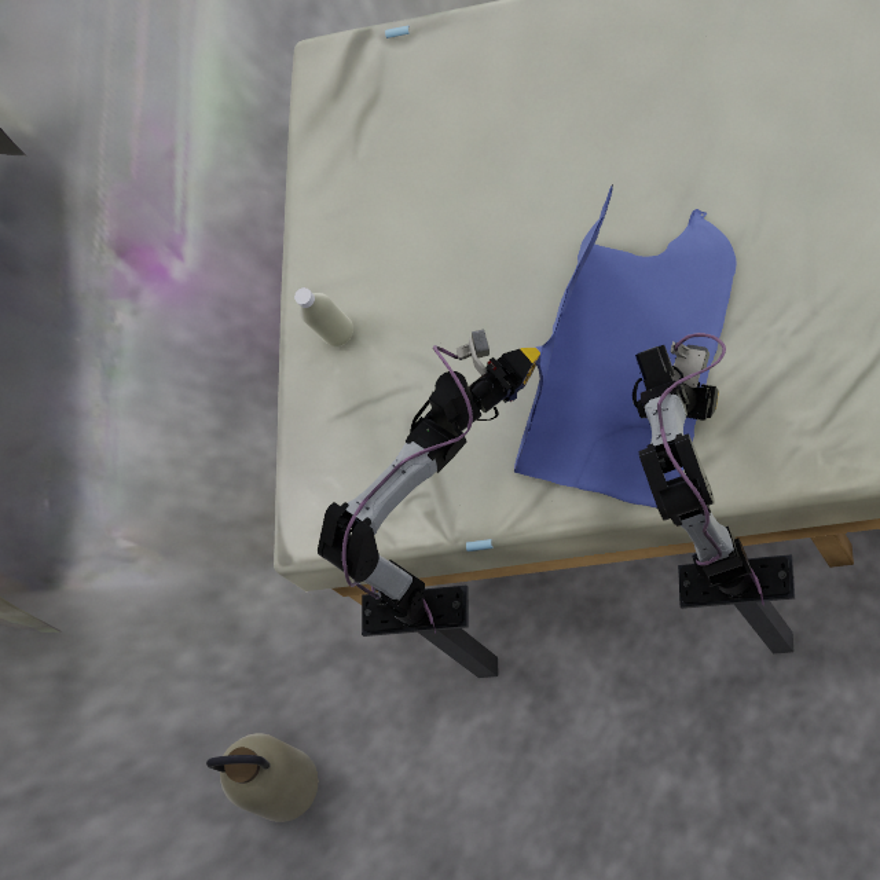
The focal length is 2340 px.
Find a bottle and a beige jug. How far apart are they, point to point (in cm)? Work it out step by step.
Bottle: at (314, 308), depth ≈ 453.2 cm
Beige jug: at (290, 778), depth ≈ 476.7 cm
Gap in the image plane ≈ 94.8 cm
Depth gap = 476.7 - 453.2 = 23.5 cm
Straight-line distance = sqrt(gap in the image plane^2 + depth gap^2) = sqrt(94.8^2 + 23.5^2) = 97.7 cm
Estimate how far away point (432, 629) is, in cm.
442.0
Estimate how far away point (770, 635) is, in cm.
456.6
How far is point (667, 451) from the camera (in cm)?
392.6
